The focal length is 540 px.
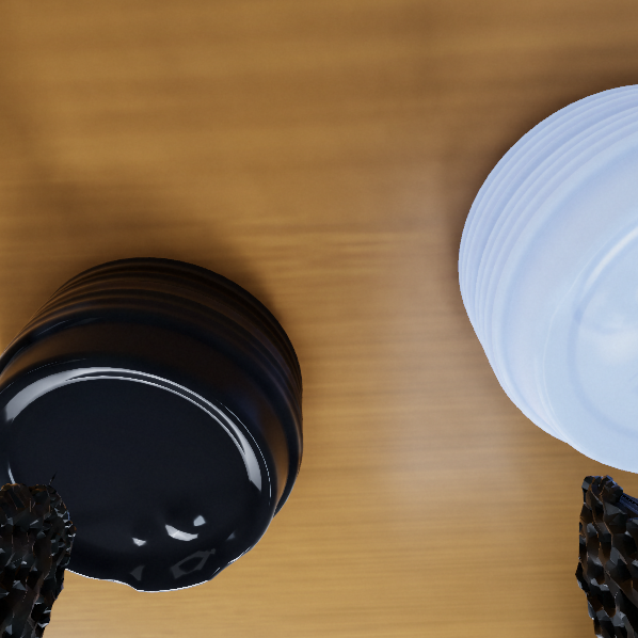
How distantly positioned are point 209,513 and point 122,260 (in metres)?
0.070

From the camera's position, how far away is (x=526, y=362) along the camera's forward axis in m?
0.109

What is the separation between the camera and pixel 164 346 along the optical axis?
119mm

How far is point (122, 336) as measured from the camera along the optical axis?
0.119 meters

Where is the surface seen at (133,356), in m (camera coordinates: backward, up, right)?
(-0.114, -0.008, -0.039)

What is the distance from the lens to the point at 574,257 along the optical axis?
0.095m

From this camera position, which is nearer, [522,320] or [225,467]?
[522,320]

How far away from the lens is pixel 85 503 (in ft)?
0.446

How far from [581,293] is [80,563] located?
0.137 m

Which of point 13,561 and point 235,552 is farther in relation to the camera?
point 235,552

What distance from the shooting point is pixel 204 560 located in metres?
0.139

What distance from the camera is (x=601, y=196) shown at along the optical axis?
0.319 feet

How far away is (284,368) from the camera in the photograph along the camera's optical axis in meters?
0.143

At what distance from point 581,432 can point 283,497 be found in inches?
3.02

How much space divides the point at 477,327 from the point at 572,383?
2.8 cm

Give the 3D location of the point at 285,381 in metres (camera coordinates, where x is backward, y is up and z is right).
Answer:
(-0.139, -0.016, -0.009)

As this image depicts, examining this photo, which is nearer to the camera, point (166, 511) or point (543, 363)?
point (543, 363)
